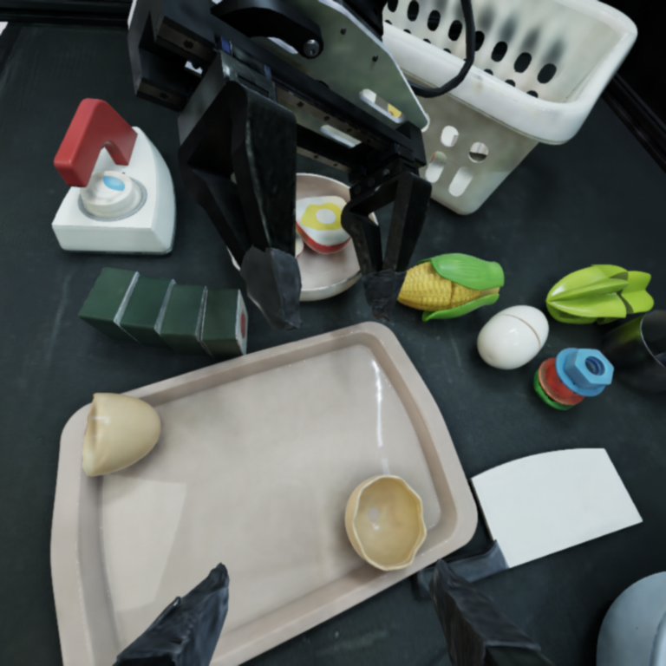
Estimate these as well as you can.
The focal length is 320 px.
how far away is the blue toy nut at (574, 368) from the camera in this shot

20.3 cm

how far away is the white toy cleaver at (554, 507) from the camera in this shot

19.8 cm

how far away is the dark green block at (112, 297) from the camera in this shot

19.3 cm

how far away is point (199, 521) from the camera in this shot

17.7 cm

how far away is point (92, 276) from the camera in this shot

23.9 cm

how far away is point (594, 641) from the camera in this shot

17.6 cm

